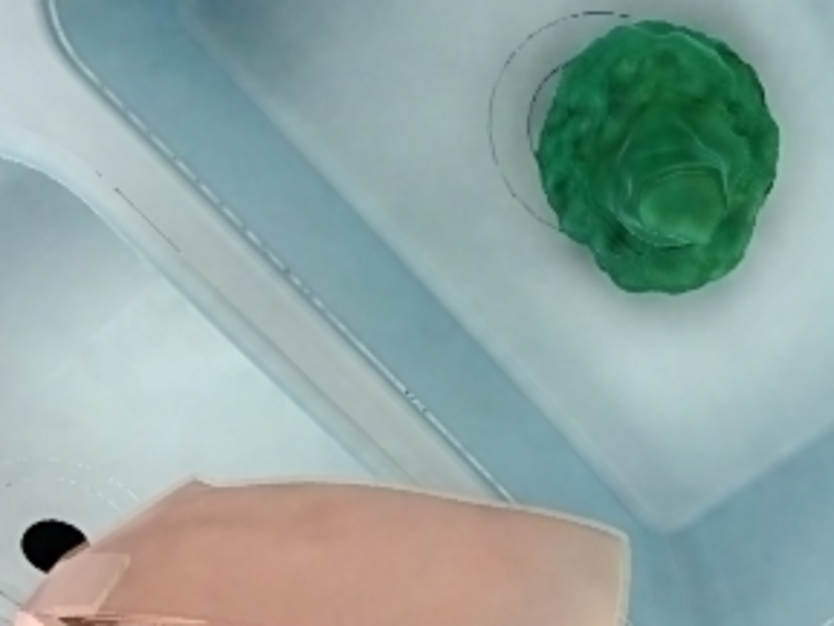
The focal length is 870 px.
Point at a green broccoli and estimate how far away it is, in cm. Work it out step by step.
Position in the image: (681, 99)
Edge pixels: (610, 277), (704, 35)
Size in the image = sqrt((704 - 610)^2 + (277 - 35)^2) = 260 px
Actual size ≈ 5.0 cm
Distance from the camera = focal length * actual size / size in the image = 870 * 5.0 / 260 = 16.7 cm
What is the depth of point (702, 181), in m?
0.141
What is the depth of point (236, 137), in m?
0.166
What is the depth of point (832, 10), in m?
0.181
